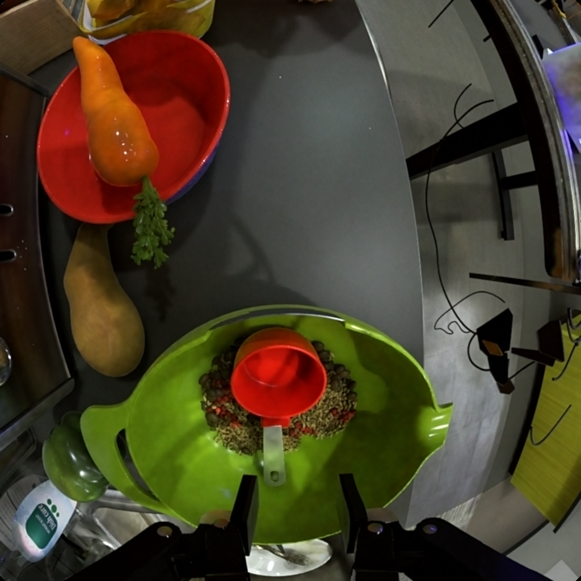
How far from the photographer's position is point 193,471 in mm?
179

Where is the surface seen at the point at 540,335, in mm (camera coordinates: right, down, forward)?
(380, 68, 302)

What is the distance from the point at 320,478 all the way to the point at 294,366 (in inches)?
4.30

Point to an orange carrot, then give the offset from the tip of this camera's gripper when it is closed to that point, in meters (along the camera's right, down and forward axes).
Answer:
[129,146], offset (-0.086, -0.169, 0.002)

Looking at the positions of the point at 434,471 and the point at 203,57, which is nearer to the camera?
the point at 203,57

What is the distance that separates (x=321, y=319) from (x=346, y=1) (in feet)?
1.033

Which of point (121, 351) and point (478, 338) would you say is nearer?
point (121, 351)

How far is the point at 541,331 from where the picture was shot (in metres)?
0.301

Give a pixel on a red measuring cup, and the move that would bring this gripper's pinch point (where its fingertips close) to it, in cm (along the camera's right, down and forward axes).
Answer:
[290, 362], offset (-0.4, -4.3, 8.8)

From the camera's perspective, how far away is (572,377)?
1017 mm

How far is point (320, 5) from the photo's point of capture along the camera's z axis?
172 millimetres

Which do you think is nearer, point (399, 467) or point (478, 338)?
point (399, 467)

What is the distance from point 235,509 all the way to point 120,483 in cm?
11.4

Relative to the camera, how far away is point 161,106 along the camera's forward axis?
6.51 inches

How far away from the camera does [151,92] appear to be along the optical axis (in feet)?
0.529

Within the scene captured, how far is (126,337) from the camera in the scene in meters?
0.162

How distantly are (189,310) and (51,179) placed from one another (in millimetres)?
147

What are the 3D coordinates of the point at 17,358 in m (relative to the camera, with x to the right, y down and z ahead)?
(-0.196, 0.049, 0.129)

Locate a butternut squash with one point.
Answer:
[104,314]

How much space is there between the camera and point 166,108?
6.54 inches
